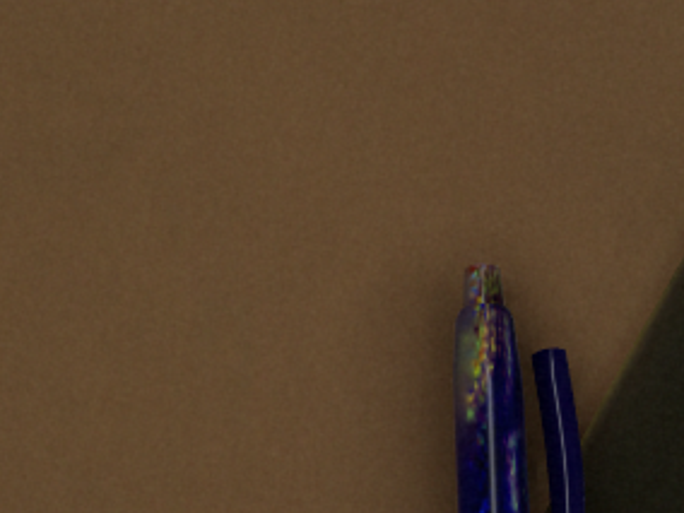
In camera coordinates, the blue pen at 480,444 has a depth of 262 mm.
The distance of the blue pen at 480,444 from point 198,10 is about 96 mm.
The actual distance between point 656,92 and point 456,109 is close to 34 mm.
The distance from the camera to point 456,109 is 297 mm.
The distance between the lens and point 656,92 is 296 mm.
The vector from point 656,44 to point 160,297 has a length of 95 mm.
